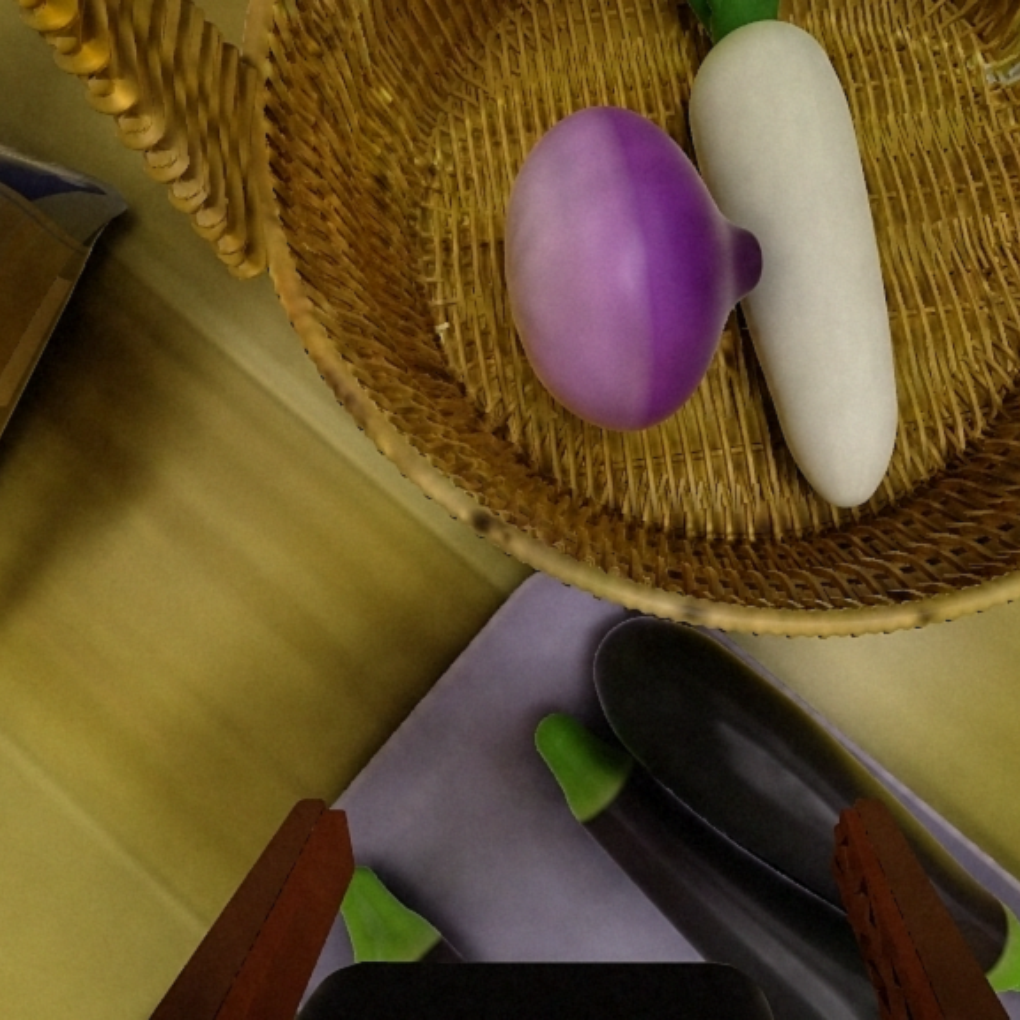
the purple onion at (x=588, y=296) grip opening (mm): 62
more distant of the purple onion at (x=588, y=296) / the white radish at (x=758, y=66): white radish
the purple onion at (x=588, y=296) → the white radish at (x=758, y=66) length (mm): 92
